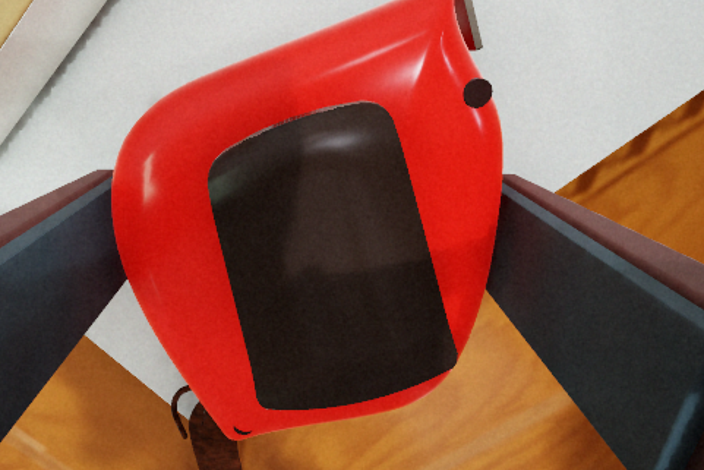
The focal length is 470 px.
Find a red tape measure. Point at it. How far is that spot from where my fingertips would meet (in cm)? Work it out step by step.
Where the fingertips would meet: at (304, 206), depth ≈ 10.9 cm
Red tape measure: at (362, 268), depth ≈ 7.9 cm
Ahead = object depth - fingertip depth = 7.9 - 10.9 = -3.0 cm
Right of the fingertips ≈ 0.9 cm
Down from the fingertips ≈ 1.4 cm
Straight-line distance = √(ahead² + right² + down²) = √((-3.0)² + 0.9² + 1.4²) = 3.4 cm
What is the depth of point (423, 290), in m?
0.082
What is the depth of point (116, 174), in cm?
8.0
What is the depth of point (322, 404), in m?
0.092
